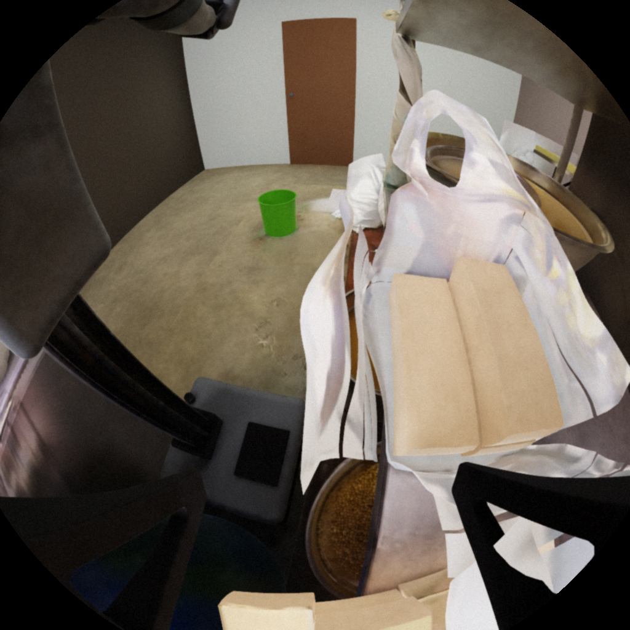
What distance is there between the tofu block at (504, 415) and the green bucket at (276, 208)?
A: 107.0 cm B: 287.8 cm C: 175.5 cm D: 65.2 cm
C

What distance is there between the spot at pixel (470, 412) and the spot at pixel (74, 177)?
A: 28.6 cm B: 44.3 cm
B

What distance is there between the spot at pixel (315, 321) and the spot at pixel (103, 390)?
A: 41.2 cm B: 84.4 cm
A

What distance is there between the spot at pixel (176, 443) and the spot at pixel (111, 363)?
A: 23.8 cm B: 100.8 cm C: 49.0 cm
C

The green bucket at (276, 208) — depth?
A: 278.0 cm B: 98.0 cm C: 58.2 cm D: 165.1 cm
D

Say the depth of the tofu block at (504, 415).
A: 32.7 cm B: 15.7 cm C: 68.1 cm
B

How much larger is the depth of the spot at pixel (173, 415) than that of the spot at pixel (103, 390)?
A: 19.9 cm B: 4.0 cm C: 6.8 cm D: 11.6 cm
A

Distance of the spot at pixel (176, 443) from the lens?
A: 41.1 cm B: 67.3 cm
B

